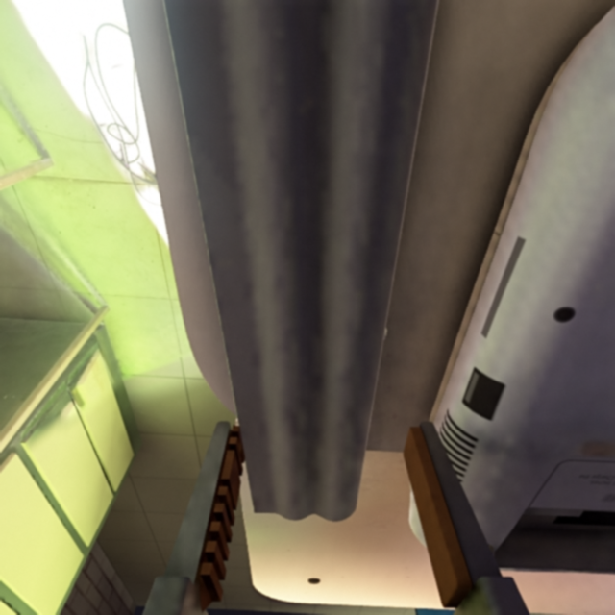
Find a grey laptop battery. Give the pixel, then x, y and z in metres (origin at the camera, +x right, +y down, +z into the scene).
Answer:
(318, 241), at (0.003, -0.016, 0.082)

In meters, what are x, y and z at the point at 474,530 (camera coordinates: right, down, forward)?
(0.038, 0.050, 0.076)

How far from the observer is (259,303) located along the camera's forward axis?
3.62 inches

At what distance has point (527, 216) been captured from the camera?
0.08m

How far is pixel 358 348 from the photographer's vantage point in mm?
98

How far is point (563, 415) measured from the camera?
0.09 meters

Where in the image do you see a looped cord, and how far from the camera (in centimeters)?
[124, 127], 73.9 centimeters

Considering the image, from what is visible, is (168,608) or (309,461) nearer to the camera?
(168,608)

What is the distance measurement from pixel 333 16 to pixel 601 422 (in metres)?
0.12

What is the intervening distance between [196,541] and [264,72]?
3.81 inches

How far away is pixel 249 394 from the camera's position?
0.11 meters

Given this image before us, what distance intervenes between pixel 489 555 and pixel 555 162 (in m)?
0.08

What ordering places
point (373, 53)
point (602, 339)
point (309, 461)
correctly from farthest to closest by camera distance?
point (309, 461)
point (602, 339)
point (373, 53)

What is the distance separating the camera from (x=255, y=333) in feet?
0.32

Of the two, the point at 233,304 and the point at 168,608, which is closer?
the point at 168,608

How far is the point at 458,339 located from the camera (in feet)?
0.38

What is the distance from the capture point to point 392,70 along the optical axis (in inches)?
2.40

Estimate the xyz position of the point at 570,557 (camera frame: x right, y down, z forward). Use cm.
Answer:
(11.6, 11.1, 14.9)

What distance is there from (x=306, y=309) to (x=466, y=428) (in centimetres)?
6.3
